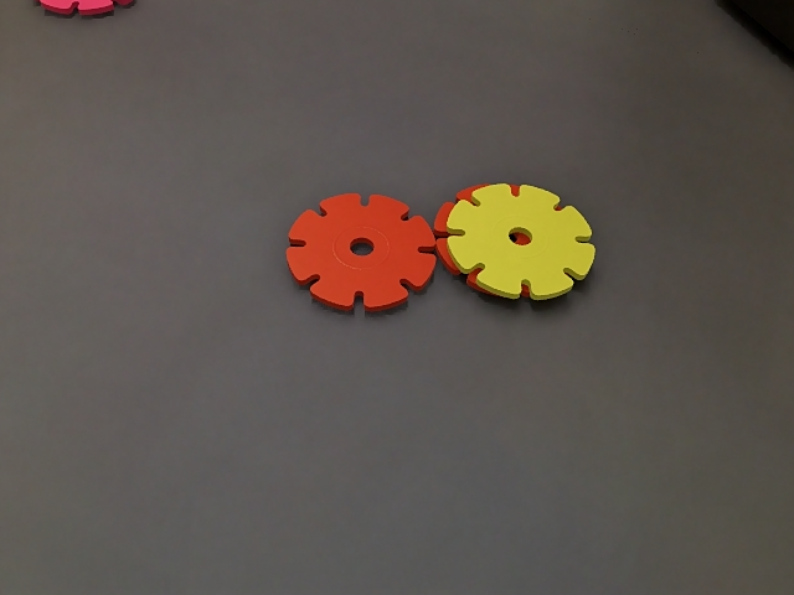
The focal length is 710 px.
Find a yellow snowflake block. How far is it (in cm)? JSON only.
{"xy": [539, 206], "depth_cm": 16.4}
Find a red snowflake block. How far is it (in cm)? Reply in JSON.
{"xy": [356, 226], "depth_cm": 16.0}
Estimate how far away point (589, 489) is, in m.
0.129
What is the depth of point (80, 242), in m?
0.156
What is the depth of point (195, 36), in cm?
20.5
